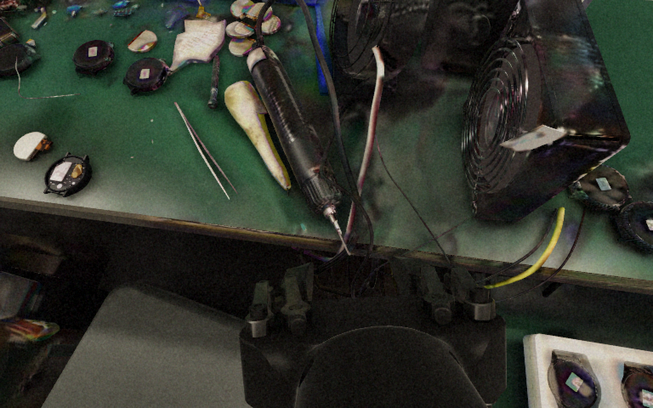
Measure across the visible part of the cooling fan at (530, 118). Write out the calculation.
True span ~ 12.5 cm
Endpoints: (500, 35), (558, 193)
Apparent span = sqrt((558 - 500)**2 + (193 - 35)**2) = 168 px
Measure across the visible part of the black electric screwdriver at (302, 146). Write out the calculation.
True span ~ 3.5 cm
Endpoints: (284, 154), (319, 139)
Apparent span = sqrt((319 - 284)**2 + (154 - 139)**2) = 38 px
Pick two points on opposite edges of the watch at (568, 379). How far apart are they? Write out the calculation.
True span ~ 4.4 cm
Endpoints: (547, 379), (594, 379)
Apparent span = 594 - 547 = 47 px
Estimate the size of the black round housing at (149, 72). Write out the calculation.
True span ~ 5.2 cm
Endpoints: (128, 87), (165, 61)
Apparent span = sqrt((165 - 128)**2 + (87 - 61)**2) = 45 px
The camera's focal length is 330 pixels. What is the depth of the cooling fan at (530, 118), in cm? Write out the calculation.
Distance from the camera = focal length * true span / apparent span = 330 * 12.5 / 168 = 24.6 cm
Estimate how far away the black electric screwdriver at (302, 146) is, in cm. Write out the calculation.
Distance from the camera = focal length * true span / apparent span = 330 * 3.5 / 38 = 30.4 cm
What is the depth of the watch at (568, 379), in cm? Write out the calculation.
Distance from the camera = focal length * true span / apparent span = 330 * 4.4 / 47 = 30.9 cm
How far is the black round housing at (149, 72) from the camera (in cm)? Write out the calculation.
Distance from the camera = focal length * true span / apparent span = 330 * 5.2 / 45 = 38.1 cm
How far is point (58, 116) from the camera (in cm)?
36.7
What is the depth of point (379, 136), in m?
0.34
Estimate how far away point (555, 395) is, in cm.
31.2
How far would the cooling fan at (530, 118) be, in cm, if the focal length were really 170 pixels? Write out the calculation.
Distance from the camera = focal length * true span / apparent span = 170 * 12.5 / 168 = 12.6 cm
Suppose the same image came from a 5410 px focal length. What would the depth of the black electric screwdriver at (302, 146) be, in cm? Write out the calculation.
Distance from the camera = focal length * true span / apparent span = 5410 * 3.5 / 38 = 498.3 cm
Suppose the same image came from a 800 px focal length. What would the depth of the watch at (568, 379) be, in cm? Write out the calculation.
Distance from the camera = focal length * true span / apparent span = 800 * 4.4 / 47 = 74.9 cm
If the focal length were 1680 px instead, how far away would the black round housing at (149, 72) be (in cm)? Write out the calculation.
Distance from the camera = focal length * true span / apparent span = 1680 * 5.2 / 45 = 194.1 cm
